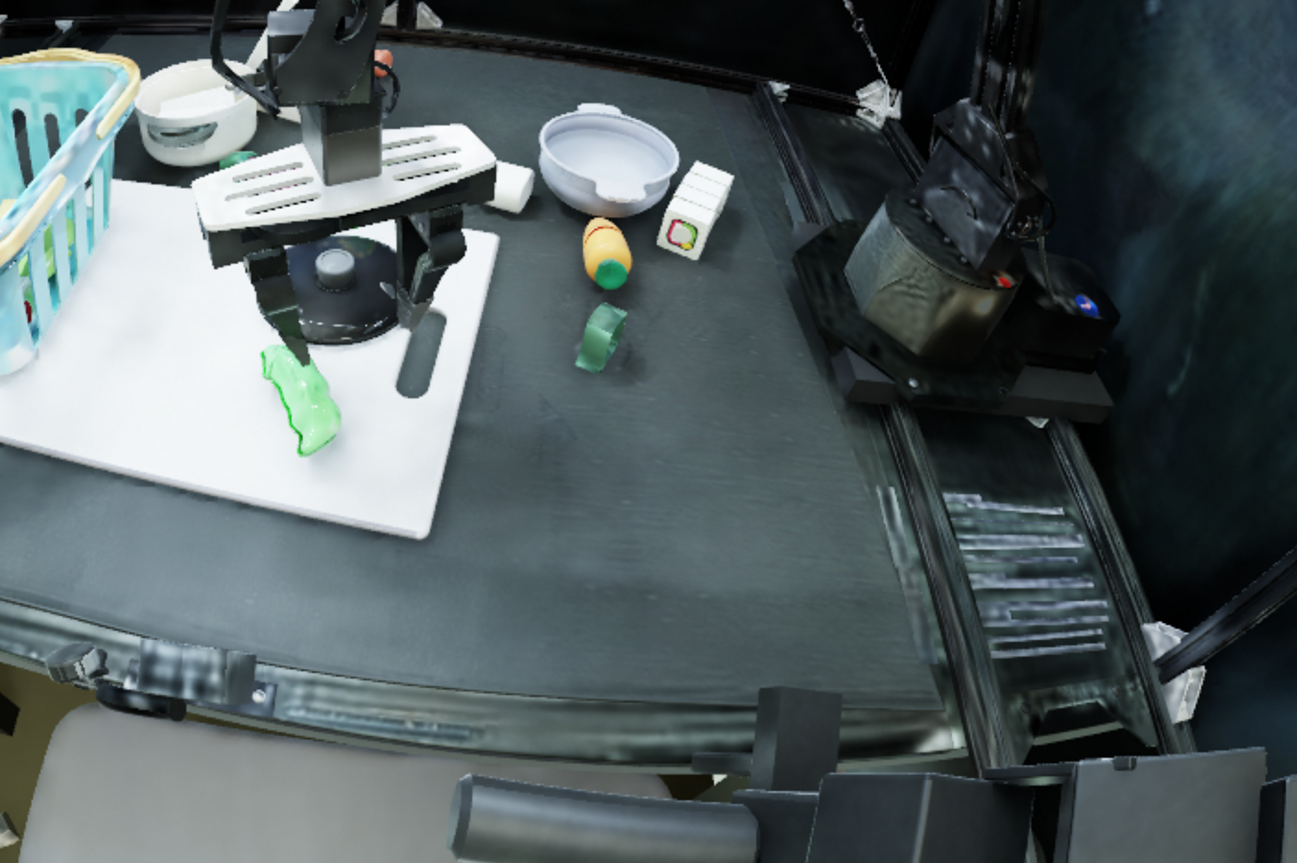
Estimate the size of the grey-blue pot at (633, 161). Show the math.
Physical span ~ 12.0 cm
Edges: (542, 130), (663, 194)
Apparent span = sqrt((663 - 542)**2 + (194 - 130)**2) = 137 px
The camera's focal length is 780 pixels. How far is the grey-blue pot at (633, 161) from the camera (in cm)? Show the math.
Depth = focal length * physical span / apparent span = 780 * 12.0 / 137 = 68.3 cm
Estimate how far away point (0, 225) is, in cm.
34.8
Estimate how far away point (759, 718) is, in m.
0.23
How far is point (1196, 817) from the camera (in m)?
0.10
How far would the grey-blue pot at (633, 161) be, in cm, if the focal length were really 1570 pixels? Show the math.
Depth = focal length * physical span / apparent span = 1570 * 12.0 / 137 = 137.5 cm
